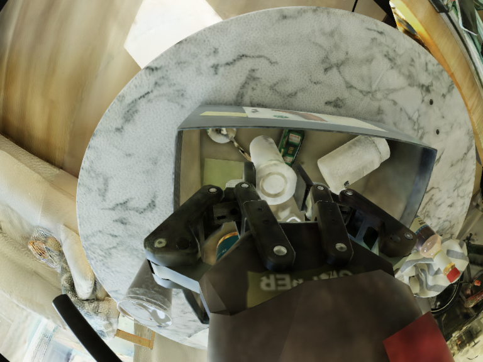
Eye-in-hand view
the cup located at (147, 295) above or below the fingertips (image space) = below
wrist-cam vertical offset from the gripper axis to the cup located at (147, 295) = down 20.3 cm
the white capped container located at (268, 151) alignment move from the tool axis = left 0.1 cm and up 1.3 cm
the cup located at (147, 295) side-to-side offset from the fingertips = left 16.4 cm
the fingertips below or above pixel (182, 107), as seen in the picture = below
